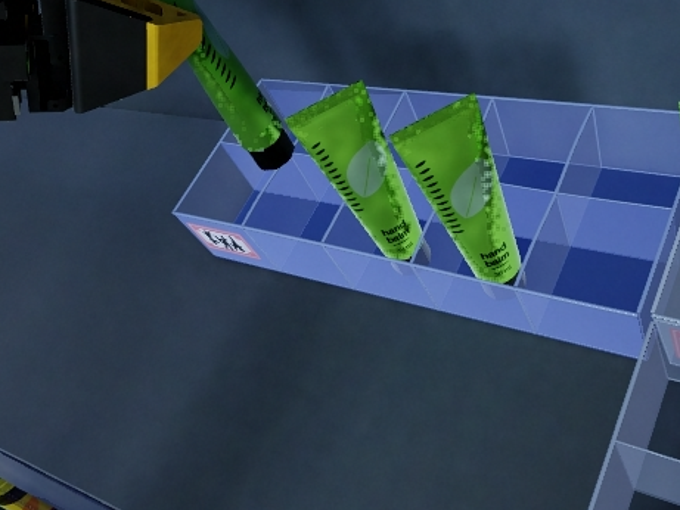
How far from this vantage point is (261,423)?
1.708ft

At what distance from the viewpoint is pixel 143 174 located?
709mm

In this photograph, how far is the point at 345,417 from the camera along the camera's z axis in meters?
0.50

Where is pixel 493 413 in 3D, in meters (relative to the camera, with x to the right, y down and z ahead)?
(0.084, 0.086, 0.467)

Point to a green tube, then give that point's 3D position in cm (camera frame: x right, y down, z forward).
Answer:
[471,201], at (6.7, -2.8, 43.3)

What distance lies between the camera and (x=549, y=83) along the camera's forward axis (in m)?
0.49

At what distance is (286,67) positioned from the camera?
601mm

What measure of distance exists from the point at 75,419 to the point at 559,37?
399mm

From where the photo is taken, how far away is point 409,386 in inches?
19.52

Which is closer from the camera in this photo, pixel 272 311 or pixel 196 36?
pixel 196 36

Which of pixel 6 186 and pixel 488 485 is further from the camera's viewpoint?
pixel 6 186

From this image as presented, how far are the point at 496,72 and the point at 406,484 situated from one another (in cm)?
24.5

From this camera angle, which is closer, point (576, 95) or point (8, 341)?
point (576, 95)

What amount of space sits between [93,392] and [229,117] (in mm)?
239

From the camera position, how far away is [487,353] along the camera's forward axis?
489 mm

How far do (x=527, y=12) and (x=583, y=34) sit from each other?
32mm

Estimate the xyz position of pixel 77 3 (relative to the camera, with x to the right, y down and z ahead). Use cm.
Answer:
(-11.2, -10.7, 35.4)

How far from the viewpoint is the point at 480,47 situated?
1.620ft
